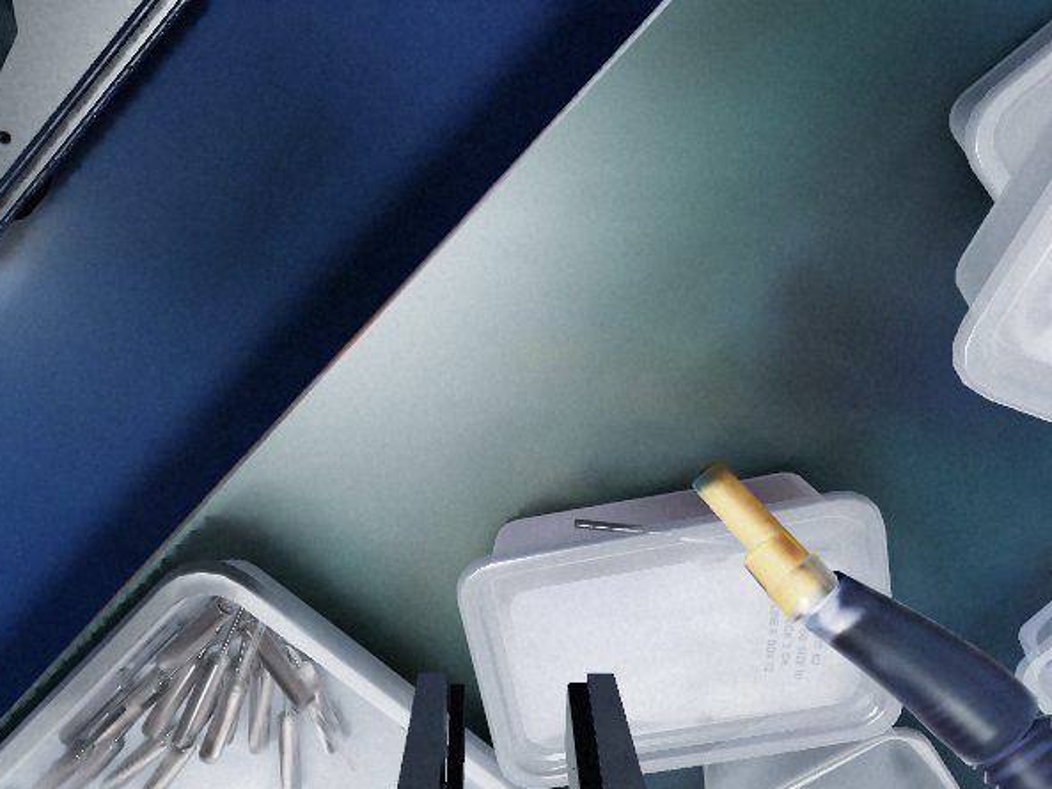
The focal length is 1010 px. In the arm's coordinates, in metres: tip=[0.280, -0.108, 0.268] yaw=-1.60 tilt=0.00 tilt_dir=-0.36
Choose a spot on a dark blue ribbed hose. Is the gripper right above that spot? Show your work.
Dark blue ribbed hose: at (910, 655)
Spot straight below the gripper: (495, 257)
Error right in the picture ≈ 0.126 m
Error up in the picture ≈ -0.089 m
Picture right, in the arm's axes = (cos(yaw), sin(yaw)) = (cos(-1.60), sin(-1.60)) = (-0.029, -1.000)
Picture up, in the arm's axes = (-sin(yaw), cos(yaw)) = (1.000, -0.029)
Move = error right × picture right + error up × picture up = 0.126 × (-0.029, -1.000) + (-0.089) × (1.000, -0.029) = (-0.093, -0.123) m
Target = tip + move = (0.280, -0.108) + (-0.093, -0.123) = (0.187, -0.231) m
Distance to move = √((-0.093)² + (-0.123)²) = 0.154 m
Lined up (within 0.02 m)? 0.154 ≥ 0.02, so no
